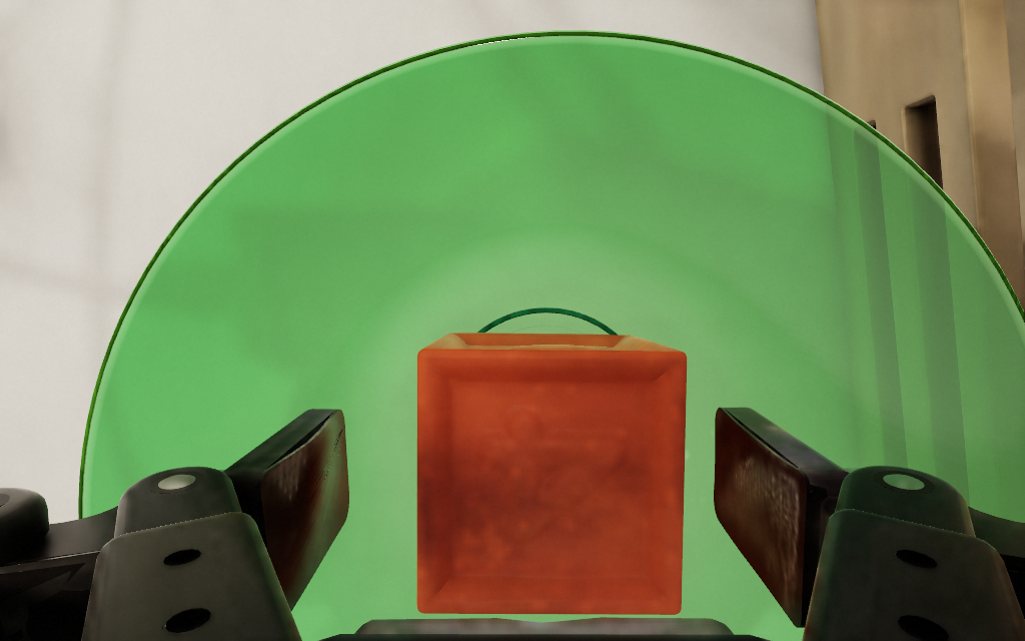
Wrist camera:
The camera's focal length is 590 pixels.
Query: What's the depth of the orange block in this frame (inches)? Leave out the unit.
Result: 4.7
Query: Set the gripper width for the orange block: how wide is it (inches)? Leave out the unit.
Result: 2.1
